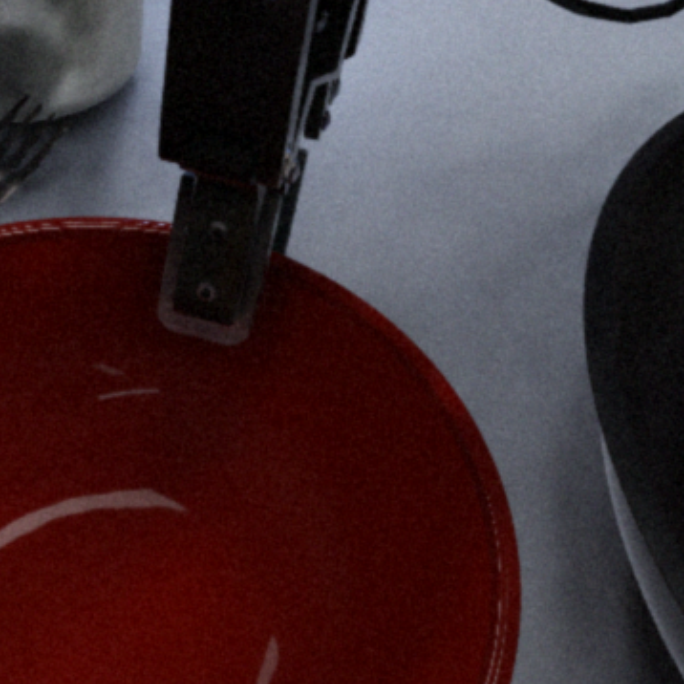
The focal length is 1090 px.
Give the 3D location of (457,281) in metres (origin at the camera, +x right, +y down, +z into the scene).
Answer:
(0.036, -0.019, 0.343)

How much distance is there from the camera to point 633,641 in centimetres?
27.1

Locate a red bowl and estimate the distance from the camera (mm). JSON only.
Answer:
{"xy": [279, 648], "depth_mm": 247}

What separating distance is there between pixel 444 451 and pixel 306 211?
0.454 feet

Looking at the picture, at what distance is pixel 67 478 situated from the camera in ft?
0.870

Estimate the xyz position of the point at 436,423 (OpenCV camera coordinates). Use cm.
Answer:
(2.1, 1.7, 23.9)

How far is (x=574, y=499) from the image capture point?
296 mm

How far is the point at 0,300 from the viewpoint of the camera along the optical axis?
10.01 inches

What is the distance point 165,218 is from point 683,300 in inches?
6.46

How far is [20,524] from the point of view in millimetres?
257

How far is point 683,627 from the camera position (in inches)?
9.01

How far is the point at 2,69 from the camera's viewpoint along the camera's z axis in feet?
1.104

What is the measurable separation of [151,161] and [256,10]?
0.583 feet

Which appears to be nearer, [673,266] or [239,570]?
[239,570]

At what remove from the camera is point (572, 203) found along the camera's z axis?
378 mm

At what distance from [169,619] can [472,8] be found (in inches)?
11.93
